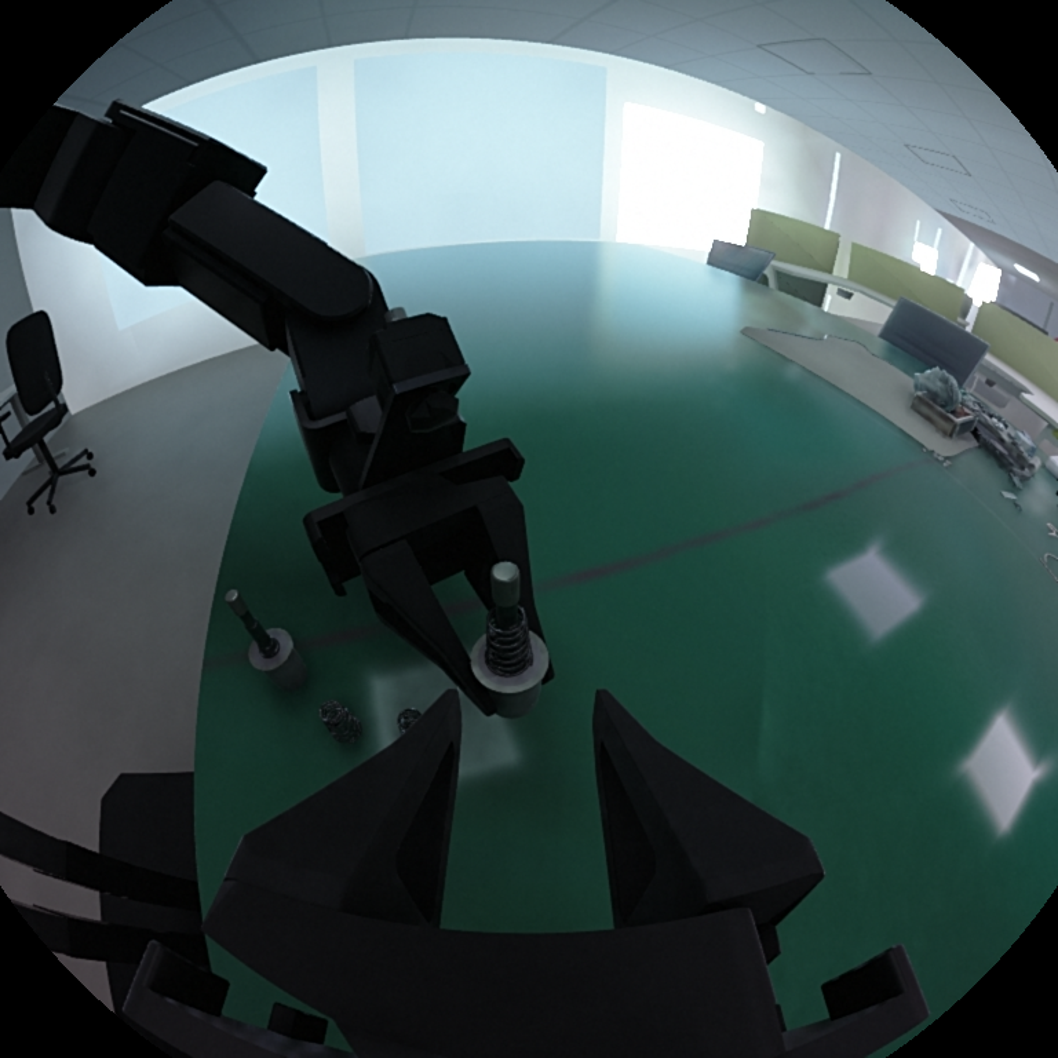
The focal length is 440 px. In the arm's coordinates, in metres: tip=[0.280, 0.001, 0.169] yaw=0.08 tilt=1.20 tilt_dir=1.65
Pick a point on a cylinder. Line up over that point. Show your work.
Cylinder: pixel (507, 690)
Spot straight below the gripper: (526, 797)
Gap right in the image ≈ -0.007 m
Gap up in the image ≈ 0.022 m
Image right, in the arm's axes = (cos(yaw), sin(yaw)) = (cos(0.08), sin(0.08)) = (0.997, 0.080)
Image up, in the arm's axes = (-sin(yaw), cos(yaw)) = (-0.080, 0.997)
Move = gap right · image right + gap up · image up = -0.007 · (0.997, 0.080) + 0.022 · (-0.080, 0.997) = (-0.009, 0.021) m
Goal = tip + move = (0.280, 0.001) + (-0.009, 0.021) = (0.271, 0.022) m
Distance to move = √((-0.009)² + 0.021²) = 0.023 m
Already lined up (within 0.02 m)? 0.023 ≥ 0.02, so no
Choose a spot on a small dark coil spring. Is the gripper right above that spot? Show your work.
Small dark coil spring: pixel (524, 623)
Spot straight below the gripper: (526, 797)
Gap right in the image ≈ -0.001 m
Gap up in the image ≈ 0.033 m
Image right, in the arm's axes = (cos(yaw), sin(yaw)) = (cos(0.08), sin(0.08)) = (0.997, 0.080)
Image up, in the arm's axes = (-sin(yaw), cos(yaw)) = (-0.080, 0.997)
Move = gap right · image right + gap up · image up = -0.001 · (0.997, 0.080) + 0.033 · (-0.080, 0.997) = (-0.004, 0.033) m
Goal = tip + move = (0.280, 0.001) + (-0.004, 0.033) = (0.276, 0.034) m
Distance to move = √((-0.004)² + 0.033²) = 0.033 m
Lined up (within 0.02 m)? 0.033 ≥ 0.02, so no
